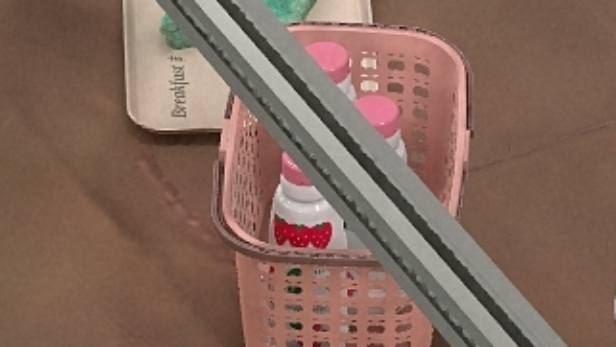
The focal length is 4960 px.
range to the pink basket at (x=403, y=332): 4.0 m
measured depth of pixel (x=48, y=334): 4.1 m
viewer distance to pixel (x=580, y=165): 4.2 m
